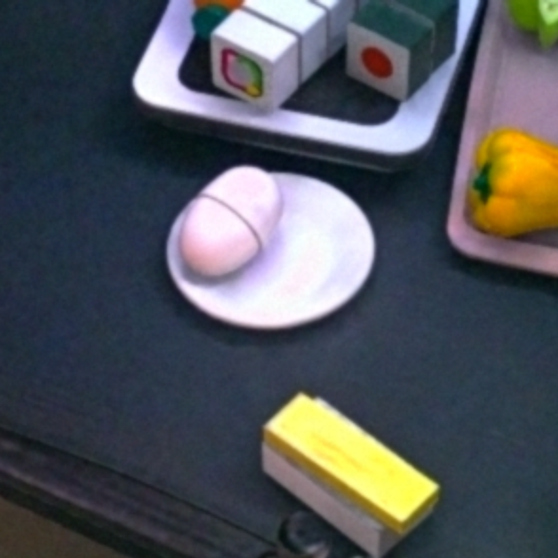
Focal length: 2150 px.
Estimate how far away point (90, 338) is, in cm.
103.1
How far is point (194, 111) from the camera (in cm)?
107.1
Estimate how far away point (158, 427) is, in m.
0.994
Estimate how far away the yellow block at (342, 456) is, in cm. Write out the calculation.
True size ≈ 7.9 cm
Edges: (278, 413), (423, 512)
Size in pixels = sqrt((423 - 278)^2 + (512 - 413)^2) = 176 px
Depth = focal length * true size / size in pixels = 2150 * 7.9 / 176 = 96.5 cm
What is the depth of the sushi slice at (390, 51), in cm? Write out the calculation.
True size ≈ 4.7 cm
Edges: (347, 29), (430, 71)
Size in pixels = sqrt((430 - 347)^2 + (71 - 29)^2) = 93 px
Depth = focal length * true size / size in pixels = 2150 * 4.7 / 93 = 108.7 cm
